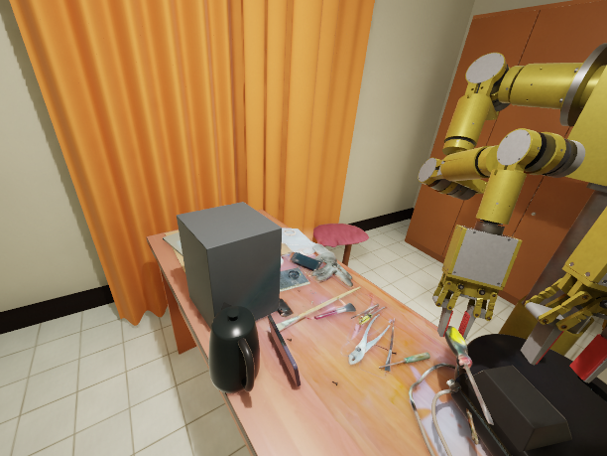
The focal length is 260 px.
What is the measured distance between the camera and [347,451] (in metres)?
0.504

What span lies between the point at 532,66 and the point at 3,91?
1.899 m

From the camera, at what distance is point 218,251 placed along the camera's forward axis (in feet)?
1.876

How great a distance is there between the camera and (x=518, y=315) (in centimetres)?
81.7

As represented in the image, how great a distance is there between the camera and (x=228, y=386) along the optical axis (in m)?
0.555

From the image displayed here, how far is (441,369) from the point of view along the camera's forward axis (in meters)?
0.678

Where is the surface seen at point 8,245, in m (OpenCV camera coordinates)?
(-1.512, 0.092, 1.278)

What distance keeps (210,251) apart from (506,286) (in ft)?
7.548

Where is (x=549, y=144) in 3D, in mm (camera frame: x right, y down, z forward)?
(384, -131, 433)

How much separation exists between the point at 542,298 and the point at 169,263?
0.993 meters

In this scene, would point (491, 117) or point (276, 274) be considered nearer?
point (276, 274)

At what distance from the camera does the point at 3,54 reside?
3.327ft

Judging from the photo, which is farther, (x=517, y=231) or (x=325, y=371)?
(x=517, y=231)

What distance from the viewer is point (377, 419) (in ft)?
1.832

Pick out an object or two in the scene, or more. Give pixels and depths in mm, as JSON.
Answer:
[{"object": "grey work glove", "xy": [327, 258], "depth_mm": 1017}, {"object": "black kettle", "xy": [237, 346], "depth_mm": 523}, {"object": "dark grey speaker", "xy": [231, 261], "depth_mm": 605}]

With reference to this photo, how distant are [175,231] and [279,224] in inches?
18.45

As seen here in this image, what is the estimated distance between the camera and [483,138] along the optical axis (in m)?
1.976

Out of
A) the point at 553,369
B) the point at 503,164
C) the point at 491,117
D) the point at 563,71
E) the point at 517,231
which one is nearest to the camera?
the point at 503,164
